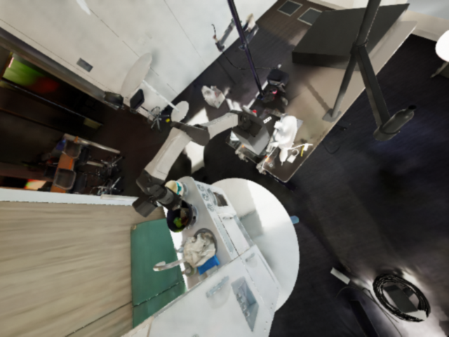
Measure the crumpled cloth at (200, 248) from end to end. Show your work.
Actual size ≈ 15.8 cm
Edge pixels: (184, 255), (214, 243)
Size in the image = √((214 - 184)² + (255 - 243)²) = 32 px
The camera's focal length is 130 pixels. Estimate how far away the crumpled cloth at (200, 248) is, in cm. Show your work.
Depth = focal length · actual size / size in the image = 130 · 15.8 / 32 = 64.2 cm
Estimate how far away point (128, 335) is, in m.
0.305
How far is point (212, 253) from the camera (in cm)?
62.4
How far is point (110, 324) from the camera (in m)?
1.131
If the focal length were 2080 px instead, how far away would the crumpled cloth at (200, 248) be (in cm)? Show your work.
Depth = focal length · actual size / size in the image = 2080 · 15.8 / 32 = 1027.0 cm
